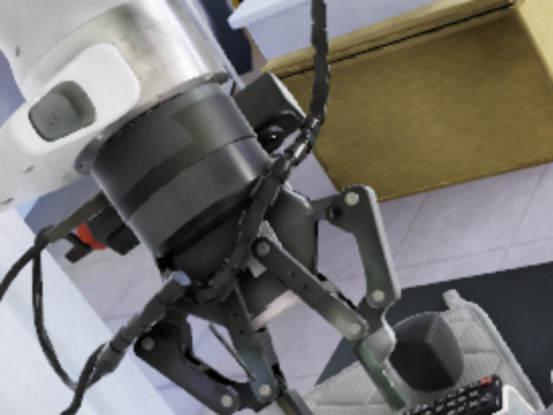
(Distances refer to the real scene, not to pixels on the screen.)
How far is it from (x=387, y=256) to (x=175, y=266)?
0.331ft

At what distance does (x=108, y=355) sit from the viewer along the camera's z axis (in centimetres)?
66.4

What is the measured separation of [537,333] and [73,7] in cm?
51.9

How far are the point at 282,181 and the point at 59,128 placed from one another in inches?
4.09

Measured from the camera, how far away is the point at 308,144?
652mm

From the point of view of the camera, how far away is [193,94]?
0.645 meters

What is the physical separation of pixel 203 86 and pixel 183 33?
0.026m

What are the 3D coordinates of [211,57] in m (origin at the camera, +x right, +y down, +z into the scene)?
(-0.031, -0.071, 0.661)

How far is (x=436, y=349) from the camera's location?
97.8cm

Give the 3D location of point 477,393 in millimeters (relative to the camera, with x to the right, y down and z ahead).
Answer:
(139, 129, 933)

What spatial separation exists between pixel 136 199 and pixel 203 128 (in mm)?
45

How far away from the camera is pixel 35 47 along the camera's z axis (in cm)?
64.5

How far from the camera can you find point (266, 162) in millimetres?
655

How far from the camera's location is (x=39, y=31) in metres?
0.644

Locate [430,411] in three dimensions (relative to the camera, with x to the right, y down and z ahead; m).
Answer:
(0.108, 0.144, 0.948)

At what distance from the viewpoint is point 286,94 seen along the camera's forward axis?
0.738 m

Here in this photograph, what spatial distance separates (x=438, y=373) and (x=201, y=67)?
41.6cm

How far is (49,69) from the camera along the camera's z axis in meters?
0.643
